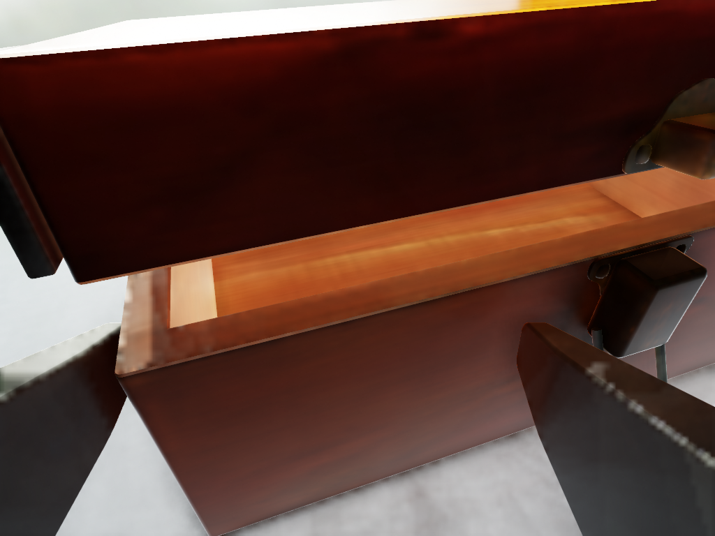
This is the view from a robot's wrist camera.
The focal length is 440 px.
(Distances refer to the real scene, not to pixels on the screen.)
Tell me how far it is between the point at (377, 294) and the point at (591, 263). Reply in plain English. Estimated: 4.7 centimetres.
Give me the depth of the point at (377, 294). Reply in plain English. 8.4 centimetres or so.
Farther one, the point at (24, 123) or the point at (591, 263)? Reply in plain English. That would be the point at (591, 263).
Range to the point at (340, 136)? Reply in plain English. About 6.2 centimetres.
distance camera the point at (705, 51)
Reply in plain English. The depth is 7.5 centimetres.
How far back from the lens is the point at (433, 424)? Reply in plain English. 11.3 centimetres or so.
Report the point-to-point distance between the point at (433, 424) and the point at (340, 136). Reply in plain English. roughly 8.1 centimetres
